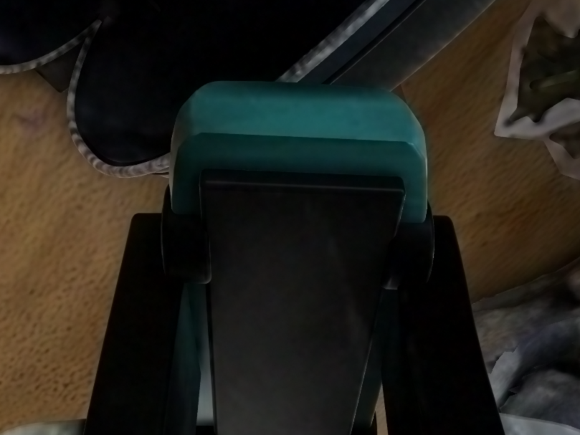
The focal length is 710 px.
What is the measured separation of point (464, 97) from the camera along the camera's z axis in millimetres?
207

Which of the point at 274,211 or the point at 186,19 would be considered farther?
the point at 186,19

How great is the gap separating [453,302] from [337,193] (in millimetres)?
18

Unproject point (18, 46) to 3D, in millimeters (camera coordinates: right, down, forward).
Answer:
(-62, -39, 163)

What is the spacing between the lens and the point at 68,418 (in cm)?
27.1

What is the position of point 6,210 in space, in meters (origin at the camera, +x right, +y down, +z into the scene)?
(-0.085, -0.002, 0.212)

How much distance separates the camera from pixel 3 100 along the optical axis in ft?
0.629

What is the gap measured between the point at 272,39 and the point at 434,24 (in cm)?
6.6

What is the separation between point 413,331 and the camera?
70 millimetres

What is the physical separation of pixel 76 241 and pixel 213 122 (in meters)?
0.166

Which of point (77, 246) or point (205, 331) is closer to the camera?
point (205, 331)

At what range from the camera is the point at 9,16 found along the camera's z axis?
6.42 inches

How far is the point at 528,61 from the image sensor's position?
0.203 m

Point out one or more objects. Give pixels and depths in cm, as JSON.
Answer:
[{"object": "toy car", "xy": [300, 311], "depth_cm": 8.1}]

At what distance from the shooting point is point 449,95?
206mm

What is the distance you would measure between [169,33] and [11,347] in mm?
131

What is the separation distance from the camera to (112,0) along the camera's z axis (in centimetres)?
17.0

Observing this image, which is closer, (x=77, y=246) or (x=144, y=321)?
(x=144, y=321)
